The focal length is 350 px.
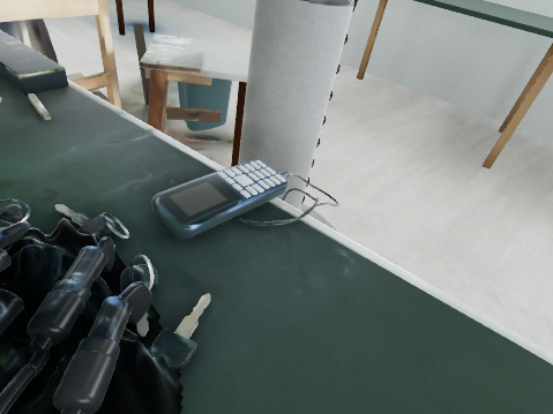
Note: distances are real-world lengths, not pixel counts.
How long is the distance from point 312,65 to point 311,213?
0.59 m

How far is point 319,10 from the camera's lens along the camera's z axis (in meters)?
0.51

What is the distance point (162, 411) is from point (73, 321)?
6.7 cm

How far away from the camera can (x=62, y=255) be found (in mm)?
224

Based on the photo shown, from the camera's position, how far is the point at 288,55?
1.820 ft

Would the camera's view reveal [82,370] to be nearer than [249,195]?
Yes

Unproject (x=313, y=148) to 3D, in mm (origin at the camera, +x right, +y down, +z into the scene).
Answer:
(73, -117, 699)

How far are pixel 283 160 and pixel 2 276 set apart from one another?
0.52 metres

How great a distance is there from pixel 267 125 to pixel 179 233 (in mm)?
414

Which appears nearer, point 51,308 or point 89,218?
point 51,308

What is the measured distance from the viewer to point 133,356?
18.4 centimetres

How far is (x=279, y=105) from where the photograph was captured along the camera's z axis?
60.7cm

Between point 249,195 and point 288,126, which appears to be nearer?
point 249,195

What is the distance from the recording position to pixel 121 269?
0.24 metres

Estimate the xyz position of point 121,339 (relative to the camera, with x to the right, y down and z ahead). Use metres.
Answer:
(-0.083, 0.071, 0.189)

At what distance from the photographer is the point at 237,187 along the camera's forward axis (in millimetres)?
303

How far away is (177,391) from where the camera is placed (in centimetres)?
18.9

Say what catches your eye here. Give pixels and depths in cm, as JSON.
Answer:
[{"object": "switch", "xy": [101, 359], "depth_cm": 16.8}, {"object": "dark rectangular block", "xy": [7, 57], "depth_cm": 41.7}, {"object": "mobile phone", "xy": [196, 211], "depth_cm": 27.3}]
